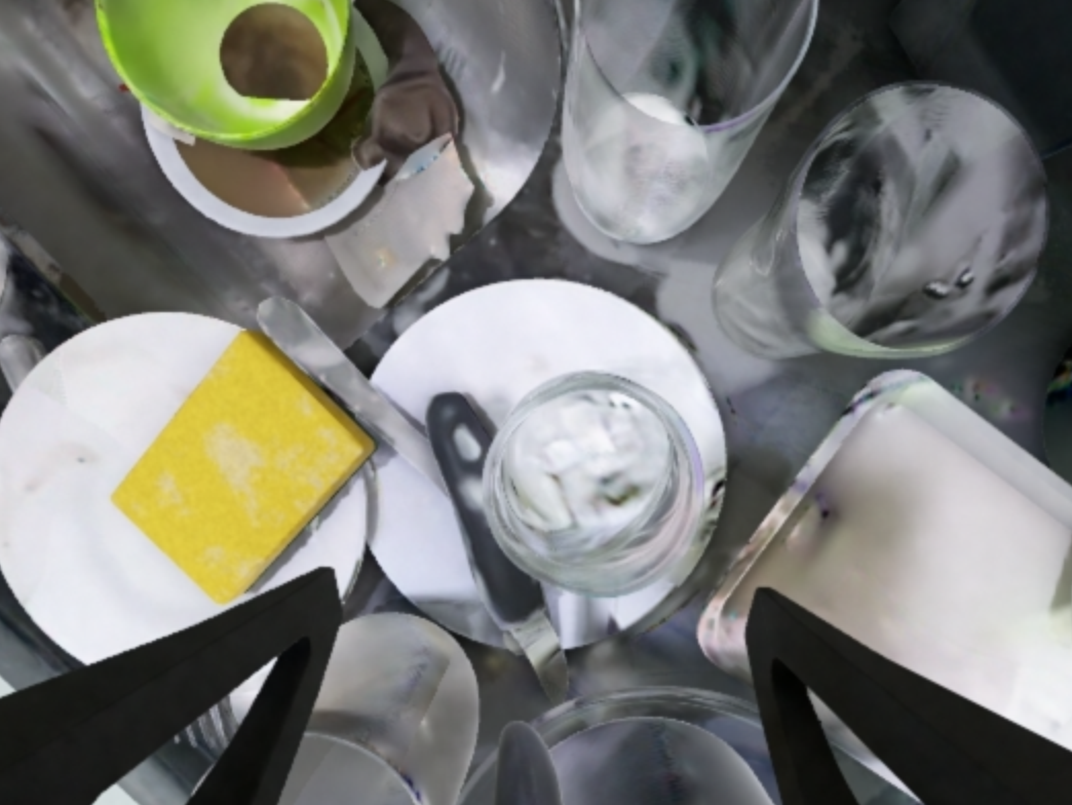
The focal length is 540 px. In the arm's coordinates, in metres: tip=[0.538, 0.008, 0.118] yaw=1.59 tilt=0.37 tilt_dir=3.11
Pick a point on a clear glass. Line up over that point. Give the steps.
Clear glass: pixel (559, 450)
Spot straight below the gripper: (548, 489)
Error right in the image ≈ 0.004 m
Error up in the image ≈ 0.020 m
Image right, in the arm's axes = (cos(yaw), sin(yaw)) = (cos(1.59), sin(1.59)) = (-0.019, 1.000)
Image up, in the arm's axes = (-sin(yaw), cos(yaw)) = (-1.000, -0.019)
Move = error right * image right + error up * image up = 0.004 * (-0.019, 1.000) + 0.020 * (-1.000, -0.019) = (-0.020, 0.004) m
Target = tip + move = (0.538, 0.008) + (-0.020, 0.004) = (0.518, 0.012) m
Distance to move = sqrt((-0.020)^2 + 0.004^2) = 0.02040 m
Already lined up (within 0.02 m)? 0.02040 >= 0.02, so no
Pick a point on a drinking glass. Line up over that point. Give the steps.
Drinking glass: pixel (660, 85)
Spot straight below the gripper: (548, 489)
Error right in the image ≈ 0.042 m
Error up in the image ≈ 0.185 m
Image right, in the arm's axes = (cos(yaw), sin(yaw)) = (cos(1.59), sin(1.59)) = (-0.019, 1.000)
Image up, in the arm's axes = (-sin(yaw), cos(yaw)) = (-1.000, -0.019)
Move = error right * image right + error up * image up = 0.042 * (-0.019, 1.000) + 0.185 * (-1.000, -0.019) = (-0.186, 0.038) m
Target = tip + move = (0.538, 0.008) + (-0.186, 0.038) = (0.352, 0.046) m
Distance to move = sqrt((-0.186)^2 + 0.038^2) = 0.190 m
Already lined up (within 0.02 m)? 0.190 >= 0.02, so no
